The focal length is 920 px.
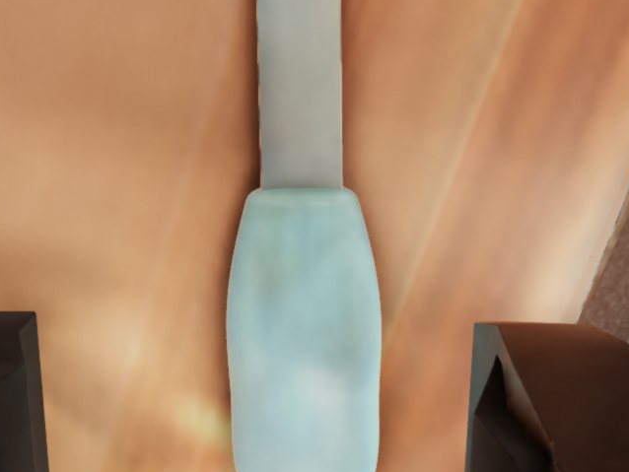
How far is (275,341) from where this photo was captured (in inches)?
4.01

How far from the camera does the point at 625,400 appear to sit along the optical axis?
6.3 centimetres

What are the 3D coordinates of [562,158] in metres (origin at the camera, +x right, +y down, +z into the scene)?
(0.028, -0.009, 0.106)

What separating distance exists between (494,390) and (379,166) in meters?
0.040

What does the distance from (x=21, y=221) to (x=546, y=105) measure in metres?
0.063

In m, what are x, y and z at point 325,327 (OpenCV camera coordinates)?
(0.001, 0.010, 0.102)

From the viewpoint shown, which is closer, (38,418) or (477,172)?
(38,418)

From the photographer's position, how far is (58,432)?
11.8cm

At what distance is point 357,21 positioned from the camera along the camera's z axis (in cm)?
10.0

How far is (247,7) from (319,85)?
12mm

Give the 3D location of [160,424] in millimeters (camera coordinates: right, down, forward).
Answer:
(-20, 24, 118)

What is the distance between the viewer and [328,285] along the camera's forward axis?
0.101 m

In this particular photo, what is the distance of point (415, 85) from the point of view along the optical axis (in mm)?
103

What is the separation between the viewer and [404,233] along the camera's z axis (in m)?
0.109

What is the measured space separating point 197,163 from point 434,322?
1.36 inches

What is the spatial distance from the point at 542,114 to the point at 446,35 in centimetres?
1.4

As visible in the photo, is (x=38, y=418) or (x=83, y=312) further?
(x=83, y=312)

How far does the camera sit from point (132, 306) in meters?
0.112

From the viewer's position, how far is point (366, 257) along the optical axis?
0.103 meters

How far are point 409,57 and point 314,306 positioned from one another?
30mm

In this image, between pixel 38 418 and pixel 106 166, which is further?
pixel 106 166
